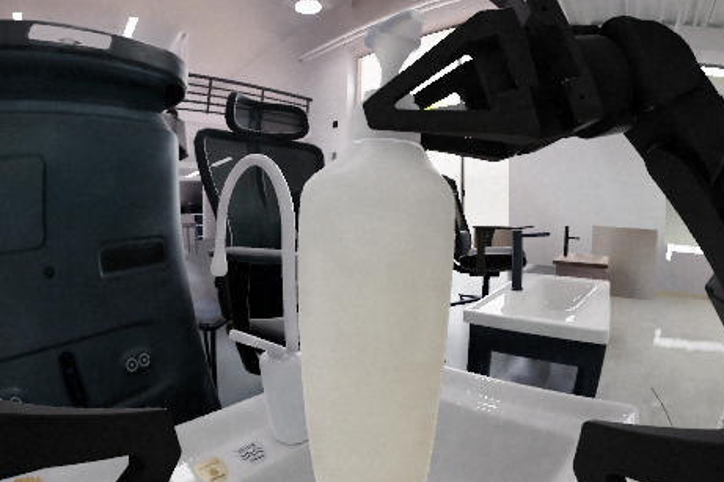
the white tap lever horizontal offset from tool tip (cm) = left by 13.6
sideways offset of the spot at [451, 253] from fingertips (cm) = right by 2.8
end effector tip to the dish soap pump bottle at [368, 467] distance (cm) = 10.2
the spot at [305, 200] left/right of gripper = left
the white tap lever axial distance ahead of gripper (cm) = 26.8
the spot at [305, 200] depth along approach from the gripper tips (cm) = 6.9
